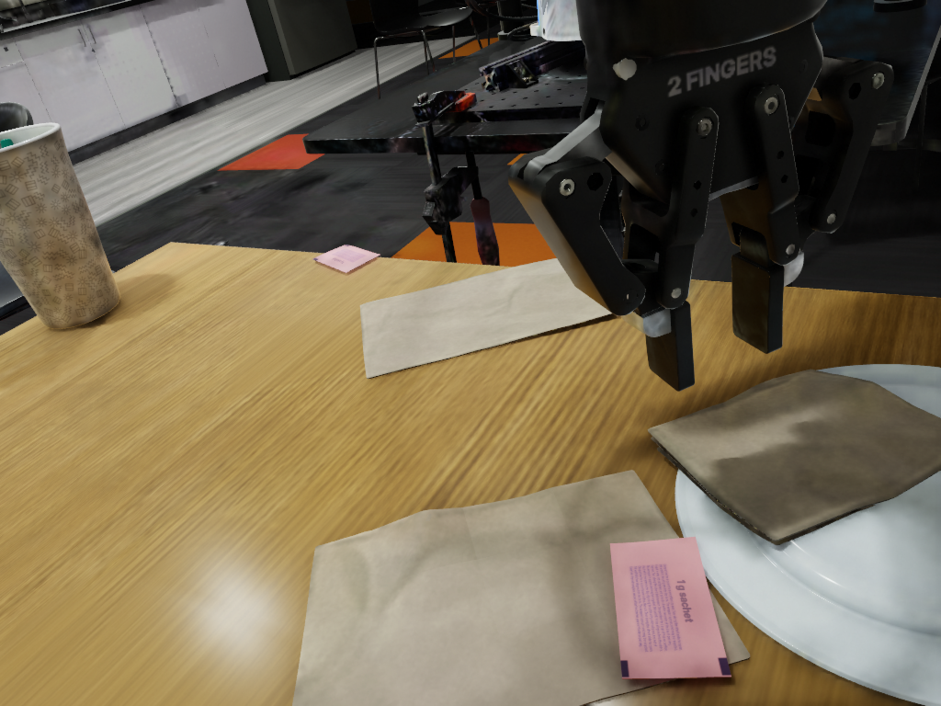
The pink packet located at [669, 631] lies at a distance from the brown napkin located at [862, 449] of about 12.0 cm.
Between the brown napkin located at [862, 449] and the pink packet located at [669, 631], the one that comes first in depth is the pink packet.
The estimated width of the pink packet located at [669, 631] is 3.5 cm.
